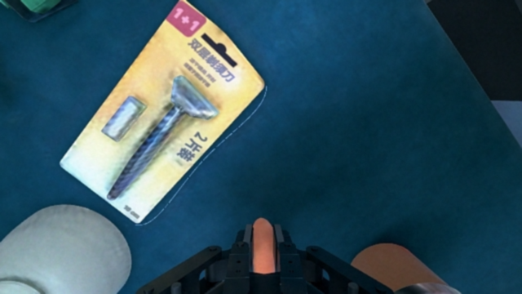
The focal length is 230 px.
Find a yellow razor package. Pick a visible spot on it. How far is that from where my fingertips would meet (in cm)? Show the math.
Where the fingertips would meet: pixel (263, 238), depth ≈ 20.1 cm
Yellow razor package: pixel (131, 131), depth ≈ 20.9 cm
Forward = object depth - fingertip depth = 20.9 - 20.1 = 0.8 cm
Right of the fingertips ≈ -11.9 cm
Down from the fingertips ≈ -9.4 cm
Distance = sqrt(forward^2 + right^2 + down^2) = sqrt(0.8^2 + (-11.9)^2 + (-9.4)^2) = 15.2 cm
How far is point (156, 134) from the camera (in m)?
0.20
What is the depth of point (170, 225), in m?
0.24
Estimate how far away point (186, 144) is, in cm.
21.2
